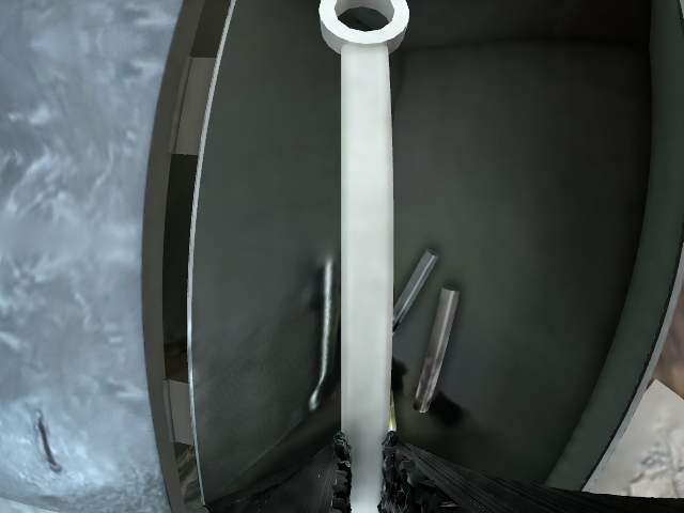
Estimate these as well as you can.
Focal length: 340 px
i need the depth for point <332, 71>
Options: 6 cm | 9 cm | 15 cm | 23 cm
23 cm
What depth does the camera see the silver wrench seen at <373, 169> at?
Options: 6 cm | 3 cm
6 cm
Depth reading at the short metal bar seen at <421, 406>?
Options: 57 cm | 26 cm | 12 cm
26 cm
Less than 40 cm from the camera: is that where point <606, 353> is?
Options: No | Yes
Yes
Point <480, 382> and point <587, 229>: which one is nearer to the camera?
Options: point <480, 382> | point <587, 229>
point <587, 229>
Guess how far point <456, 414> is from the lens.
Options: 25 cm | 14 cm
25 cm
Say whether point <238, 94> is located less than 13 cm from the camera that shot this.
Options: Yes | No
No
